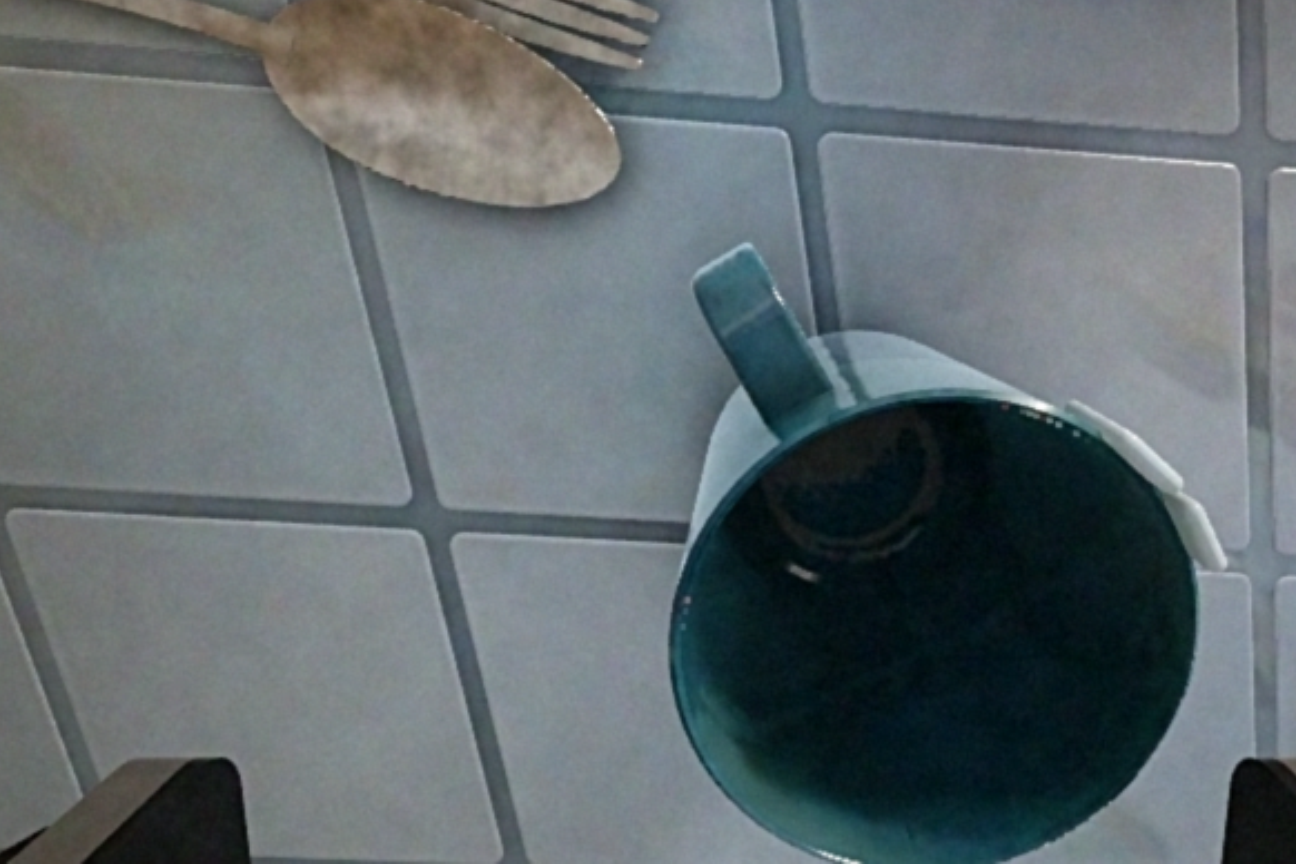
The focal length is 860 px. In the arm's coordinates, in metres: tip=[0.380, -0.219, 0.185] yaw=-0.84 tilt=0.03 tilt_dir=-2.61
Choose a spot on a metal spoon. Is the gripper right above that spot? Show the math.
Metal spoon: at (464, 136)
Going straight down, the gripper lands at: (746, 422)
Error right in the picture ≈ -0.066 m
Error up in the picture ≈ 0.069 m
Picture right, in the arm's axes = (cos(yaw), sin(yaw)) = (cos(-0.84), sin(-0.84)) = (0.667, -0.745)
Picture up, in the arm's axes = (-sin(yaw), cos(yaw)) = (0.745, 0.667)
Move = error right × picture right + error up × picture up = -0.066 × (0.667, -0.745) + 0.069 × (0.745, 0.667) = (0.007, 0.095) m
Target = tip + move = (0.380, -0.219) + (0.007, 0.095) = (0.387, -0.124) m
Length of the move = √(0.007² + 0.095²) = 0.095 m
Lined up (within 0.02 m)? 0.095 ≥ 0.02, so no
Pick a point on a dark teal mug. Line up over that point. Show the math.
Dark teal mug: at (1020, 680)
Going straight down, the gripper lands at: (746, 422)
Error right in the picture ≈ 0.055 m
Error up in the picture ≈ -0.040 m
Picture right, in the arm's axes = (cos(yaw), sin(yaw)) = (cos(-0.84), sin(-0.84)) = (0.667, -0.745)
Picture up, in the arm's axes = (-sin(yaw), cos(yaw)) = (0.745, 0.667)
Move = error right × picture right + error up × picture up = 0.055 × (0.667, -0.745) + (-0.040) × (0.745, 0.667) = (0.007, -0.068) m
Target = tip + move = (0.380, -0.219) + (0.007, -0.068) = (0.387, -0.287) m
Length of the move = √(0.007² + (-0.068)²) = 0.068 m
Lined up already (within 0.02 m)? 0.068 ≥ 0.02, so no
